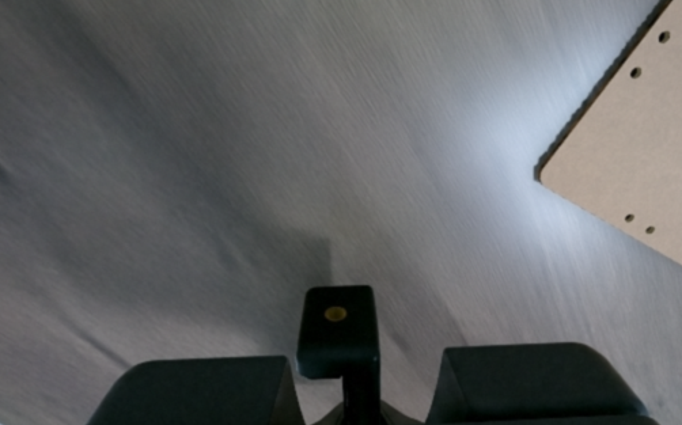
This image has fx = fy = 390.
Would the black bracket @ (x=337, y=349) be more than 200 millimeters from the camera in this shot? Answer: no
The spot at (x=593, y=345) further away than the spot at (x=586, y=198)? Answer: yes
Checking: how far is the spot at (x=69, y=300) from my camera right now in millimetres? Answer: 168 millimeters
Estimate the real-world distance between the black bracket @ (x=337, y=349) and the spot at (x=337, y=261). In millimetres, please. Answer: 55 millimeters
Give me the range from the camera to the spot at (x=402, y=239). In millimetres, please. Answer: 155 millimeters
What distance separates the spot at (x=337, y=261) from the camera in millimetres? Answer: 159 millimeters
